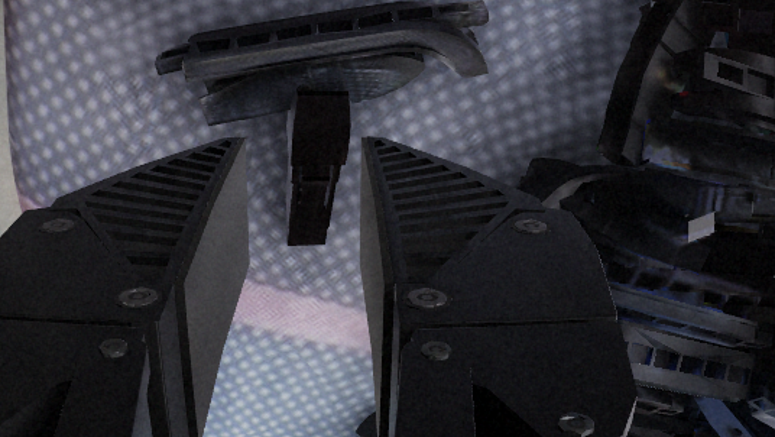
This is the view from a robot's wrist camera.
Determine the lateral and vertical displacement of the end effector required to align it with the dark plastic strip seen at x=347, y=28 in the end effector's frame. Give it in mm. 9 mm right, 32 mm up
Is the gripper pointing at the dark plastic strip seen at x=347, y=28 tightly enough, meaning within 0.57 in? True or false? false
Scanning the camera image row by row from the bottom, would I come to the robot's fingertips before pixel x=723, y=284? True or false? false
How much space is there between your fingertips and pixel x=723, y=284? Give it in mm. 115 mm
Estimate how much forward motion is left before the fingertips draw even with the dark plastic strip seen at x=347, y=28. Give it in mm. 33 mm
